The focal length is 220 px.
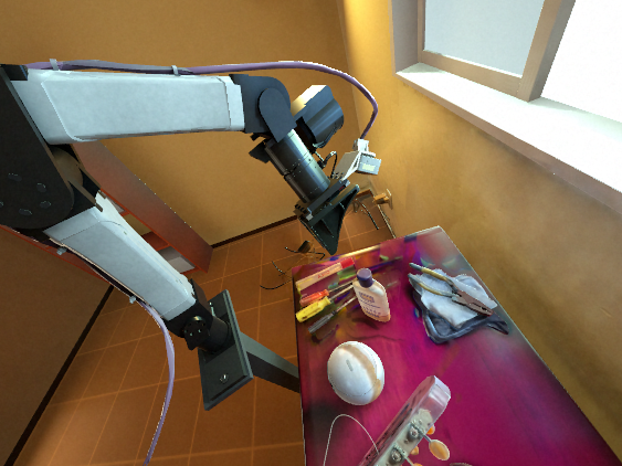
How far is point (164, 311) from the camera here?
317 millimetres

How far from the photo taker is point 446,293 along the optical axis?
18.14 inches

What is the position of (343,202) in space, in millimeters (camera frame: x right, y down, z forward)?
(50, -50, 369)

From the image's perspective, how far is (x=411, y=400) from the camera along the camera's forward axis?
324mm

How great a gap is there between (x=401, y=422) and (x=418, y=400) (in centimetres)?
3.8

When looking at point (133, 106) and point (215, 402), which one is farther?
point (215, 402)

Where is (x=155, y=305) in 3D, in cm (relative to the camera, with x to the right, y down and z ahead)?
(-23.1, 10.6, 30.8)

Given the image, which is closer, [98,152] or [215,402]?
[215,402]

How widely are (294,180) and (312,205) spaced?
48mm

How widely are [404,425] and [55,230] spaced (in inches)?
17.81

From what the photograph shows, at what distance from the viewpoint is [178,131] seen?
239 millimetres

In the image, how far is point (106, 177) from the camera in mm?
1432

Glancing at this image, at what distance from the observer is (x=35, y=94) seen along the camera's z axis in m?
0.165

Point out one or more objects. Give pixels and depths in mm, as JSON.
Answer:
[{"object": "guitar headstock", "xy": [430, 401], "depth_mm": 279}, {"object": "medium yellow screwdriver", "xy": [318, 306], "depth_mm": 545}, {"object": "white sphere", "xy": [354, 384], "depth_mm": 368}, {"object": "cream bottle", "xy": [377, 296], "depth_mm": 405}, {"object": "folded cloth", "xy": [451, 315], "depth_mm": 441}]

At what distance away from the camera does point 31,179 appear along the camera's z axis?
6.83 inches

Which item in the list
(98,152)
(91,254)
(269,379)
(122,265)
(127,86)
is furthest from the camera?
(98,152)

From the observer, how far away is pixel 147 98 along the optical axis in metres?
0.210

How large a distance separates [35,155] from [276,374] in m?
0.667
